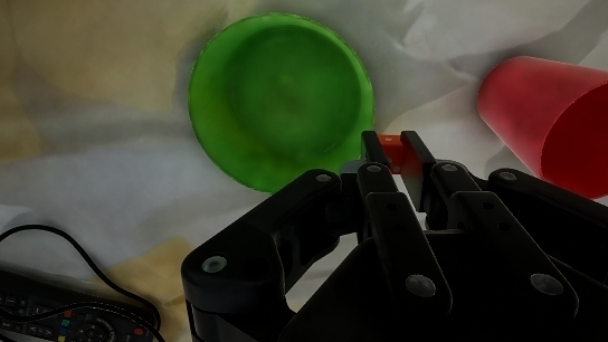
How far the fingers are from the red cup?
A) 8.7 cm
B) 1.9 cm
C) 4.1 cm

A)

